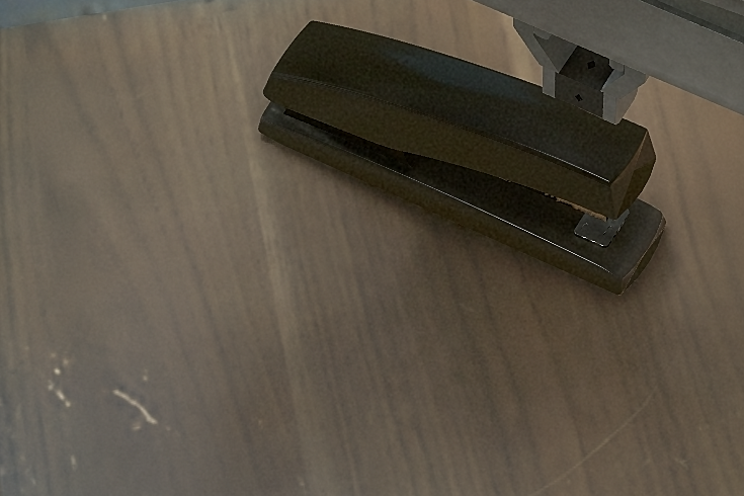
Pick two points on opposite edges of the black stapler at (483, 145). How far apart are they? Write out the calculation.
Real span ≈ 15.5 cm
Opposite edges: (282, 55), (664, 226)
Span in pixels = √((664 - 282)² + (226 - 55)²) = 419 px
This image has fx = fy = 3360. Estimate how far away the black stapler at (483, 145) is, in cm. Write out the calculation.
Depth = focal length × real span / span in pixels = 3360 × 15.5 / 419 = 124.3 cm
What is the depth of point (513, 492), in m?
1.182
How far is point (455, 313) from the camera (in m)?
1.227
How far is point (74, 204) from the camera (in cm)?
125.4
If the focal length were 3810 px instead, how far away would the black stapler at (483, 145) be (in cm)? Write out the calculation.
Depth = focal length × real span / span in pixels = 3810 × 15.5 / 419 = 140.9 cm
